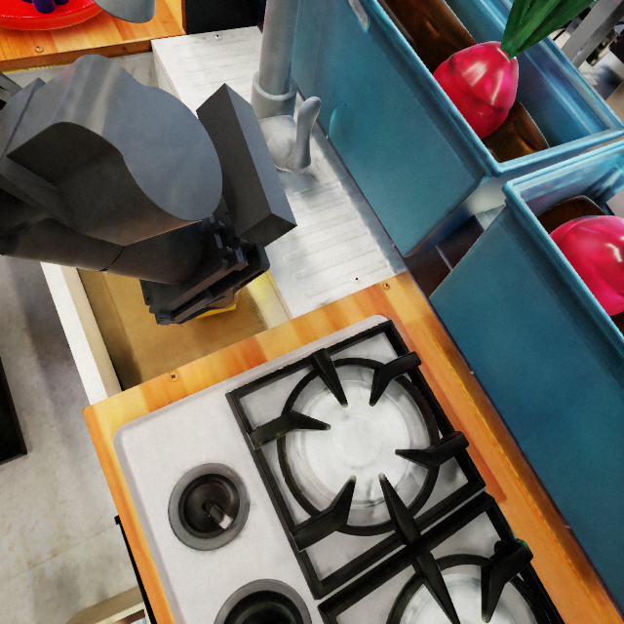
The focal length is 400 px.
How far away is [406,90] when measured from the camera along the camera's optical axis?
0.230 meters

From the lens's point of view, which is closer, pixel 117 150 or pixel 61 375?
pixel 117 150

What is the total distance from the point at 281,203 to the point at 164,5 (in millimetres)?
357

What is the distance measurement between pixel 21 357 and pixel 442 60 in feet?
2.896

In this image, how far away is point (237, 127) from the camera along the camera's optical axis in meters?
0.223

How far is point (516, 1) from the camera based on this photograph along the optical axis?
215 millimetres

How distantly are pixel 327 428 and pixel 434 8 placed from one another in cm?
28.2

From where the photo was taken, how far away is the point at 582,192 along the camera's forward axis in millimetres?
246

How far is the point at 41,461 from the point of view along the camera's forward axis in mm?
733

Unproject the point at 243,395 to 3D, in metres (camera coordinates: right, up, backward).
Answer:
(-0.047, -0.057, -0.274)

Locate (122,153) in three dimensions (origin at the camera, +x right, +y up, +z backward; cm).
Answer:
(-7.0, 5.9, -14.8)

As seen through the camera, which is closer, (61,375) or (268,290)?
(268,290)

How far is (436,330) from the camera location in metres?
0.345

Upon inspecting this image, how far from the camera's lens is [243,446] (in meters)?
0.267

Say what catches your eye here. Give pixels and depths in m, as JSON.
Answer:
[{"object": "gray faucet", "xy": [277, 77], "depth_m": 0.291}, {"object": "stove knob", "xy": [199, 508], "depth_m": 0.236}]

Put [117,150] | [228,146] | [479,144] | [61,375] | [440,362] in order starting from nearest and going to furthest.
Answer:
[117,150], [479,144], [228,146], [440,362], [61,375]

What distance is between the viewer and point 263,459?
255 mm

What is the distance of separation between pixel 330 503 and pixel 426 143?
9.24 inches
